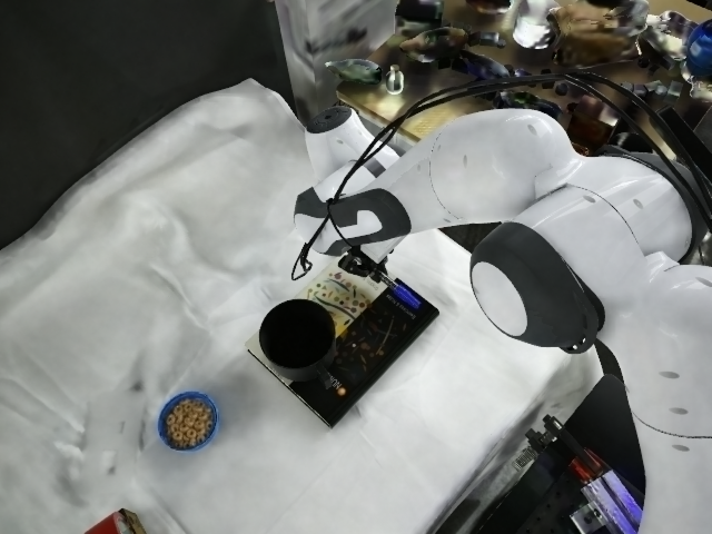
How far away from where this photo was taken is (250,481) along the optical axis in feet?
3.39

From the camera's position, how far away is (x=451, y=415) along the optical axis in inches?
42.27

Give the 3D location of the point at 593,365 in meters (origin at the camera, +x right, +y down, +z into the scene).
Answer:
(0.460, 0.191, 1.229)

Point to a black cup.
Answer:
[308,343]

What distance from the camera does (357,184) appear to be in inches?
32.72

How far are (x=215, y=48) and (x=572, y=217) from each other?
3.346 feet

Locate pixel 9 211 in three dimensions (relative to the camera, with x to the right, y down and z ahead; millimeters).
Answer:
(-637, -101, 1165)

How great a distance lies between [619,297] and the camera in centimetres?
48.0

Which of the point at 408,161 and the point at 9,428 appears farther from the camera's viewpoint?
the point at 9,428

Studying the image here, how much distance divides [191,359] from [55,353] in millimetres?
257

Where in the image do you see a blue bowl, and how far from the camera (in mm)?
(200, 421), 1050 mm

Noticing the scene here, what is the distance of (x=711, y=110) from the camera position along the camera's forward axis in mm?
2312

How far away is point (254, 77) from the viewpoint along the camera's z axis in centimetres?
143.8

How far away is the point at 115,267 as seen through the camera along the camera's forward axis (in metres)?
1.24

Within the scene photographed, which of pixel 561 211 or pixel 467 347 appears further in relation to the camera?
pixel 467 347

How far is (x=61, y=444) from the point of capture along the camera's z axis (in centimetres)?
107.4

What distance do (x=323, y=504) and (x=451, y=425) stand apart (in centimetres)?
24.6

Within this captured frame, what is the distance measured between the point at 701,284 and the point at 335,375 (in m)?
0.71

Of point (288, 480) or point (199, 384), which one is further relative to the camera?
point (199, 384)
